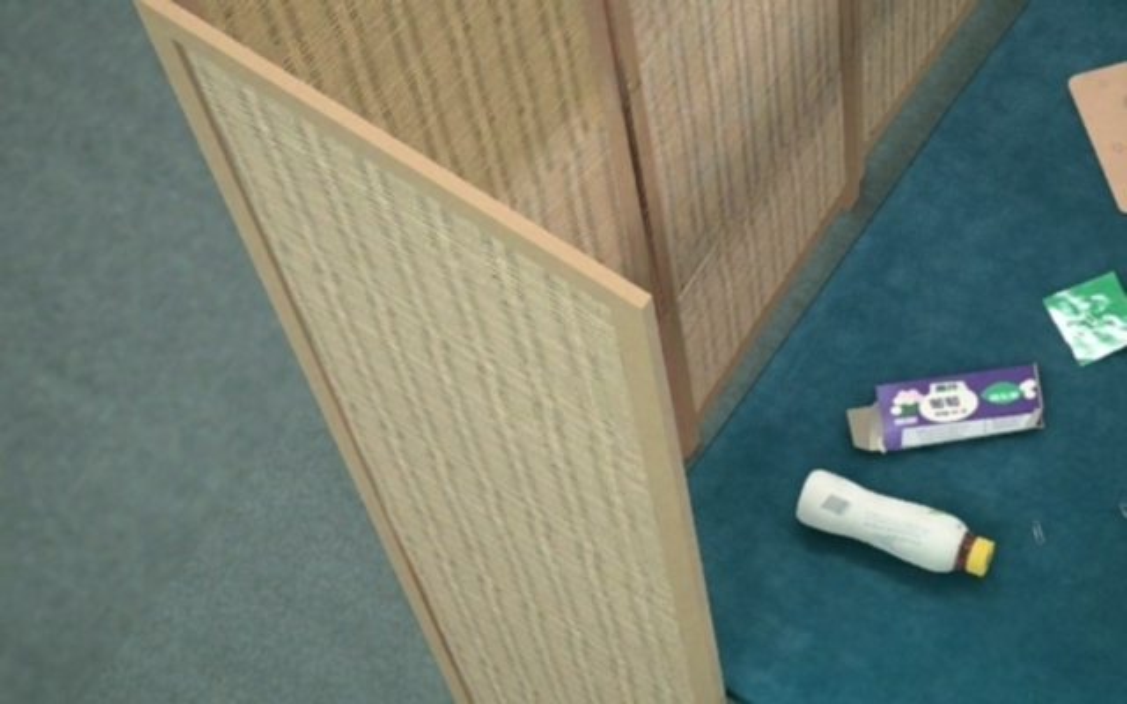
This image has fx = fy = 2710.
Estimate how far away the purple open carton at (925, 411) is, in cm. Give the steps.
True size: about 21.7 cm
Opposite edges: (849, 423), (1040, 394)
Apparent size = sqrt((1040 - 849)^2 + (423 - 394)^2) = 193 px
Depth = focal length * true size / apparent size = 2710 * 21.7 / 193 = 304.7 cm
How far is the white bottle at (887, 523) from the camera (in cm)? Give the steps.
True size: about 19.5 cm
Opposite edges: (801, 493), (970, 552)
Apparent size = sqrt((970 - 801)^2 + (552 - 493)^2) = 179 px
Depth = focal length * true size / apparent size = 2710 * 19.5 / 179 = 295.2 cm
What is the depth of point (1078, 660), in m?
2.929
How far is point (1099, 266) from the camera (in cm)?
314.7
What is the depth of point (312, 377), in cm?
287.4
